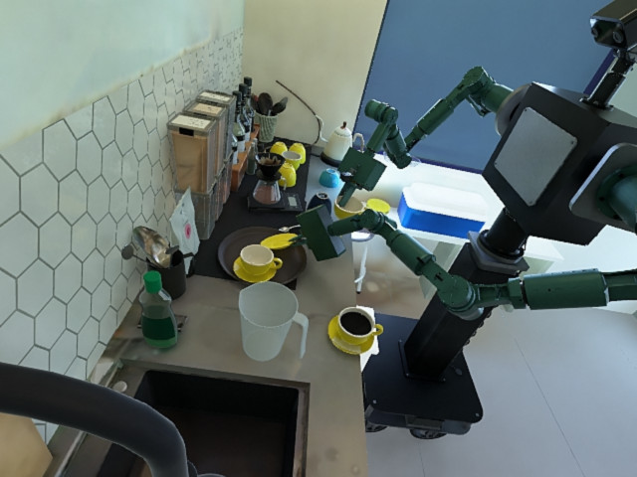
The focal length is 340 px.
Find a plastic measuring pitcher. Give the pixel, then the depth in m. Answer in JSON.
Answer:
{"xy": [270, 319], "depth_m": 0.851}

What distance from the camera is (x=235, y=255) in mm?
1049

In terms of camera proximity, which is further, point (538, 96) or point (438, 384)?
point (438, 384)

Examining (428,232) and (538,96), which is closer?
(538,96)

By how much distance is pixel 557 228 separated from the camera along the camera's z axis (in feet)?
2.644

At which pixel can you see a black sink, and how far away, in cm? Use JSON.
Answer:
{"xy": [183, 397], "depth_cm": 83.2}

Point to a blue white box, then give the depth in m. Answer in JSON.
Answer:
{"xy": [438, 219], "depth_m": 1.872}

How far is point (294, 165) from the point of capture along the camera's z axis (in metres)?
1.502

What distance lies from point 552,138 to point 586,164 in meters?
0.114

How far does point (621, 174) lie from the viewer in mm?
625

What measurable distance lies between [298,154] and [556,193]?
3.432ft

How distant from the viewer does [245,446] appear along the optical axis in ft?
2.727

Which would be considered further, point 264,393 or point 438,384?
point 438,384

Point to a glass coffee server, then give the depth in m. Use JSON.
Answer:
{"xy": [264, 189], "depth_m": 1.230}

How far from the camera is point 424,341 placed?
1.283 m

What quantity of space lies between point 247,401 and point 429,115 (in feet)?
3.520

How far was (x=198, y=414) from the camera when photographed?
867 millimetres

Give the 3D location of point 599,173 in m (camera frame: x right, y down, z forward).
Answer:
(0.539, -0.125, 0.647)

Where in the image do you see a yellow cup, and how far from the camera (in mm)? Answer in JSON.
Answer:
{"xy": [361, 328], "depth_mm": 863}

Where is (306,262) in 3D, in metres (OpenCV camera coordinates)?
(-0.039, 0.077, 1.065)

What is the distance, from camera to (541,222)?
0.797 metres

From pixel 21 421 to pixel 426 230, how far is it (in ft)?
5.919
